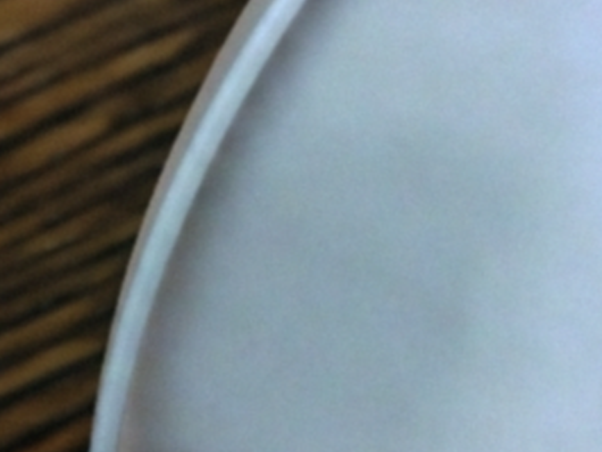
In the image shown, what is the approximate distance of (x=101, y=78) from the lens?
177mm

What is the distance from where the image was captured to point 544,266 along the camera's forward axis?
0.636ft

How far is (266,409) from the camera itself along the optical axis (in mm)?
189

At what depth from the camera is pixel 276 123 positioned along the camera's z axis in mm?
175

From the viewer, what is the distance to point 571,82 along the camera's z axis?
0.607ft

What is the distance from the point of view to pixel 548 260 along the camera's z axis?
0.635 ft

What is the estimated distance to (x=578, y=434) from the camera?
0.21 metres
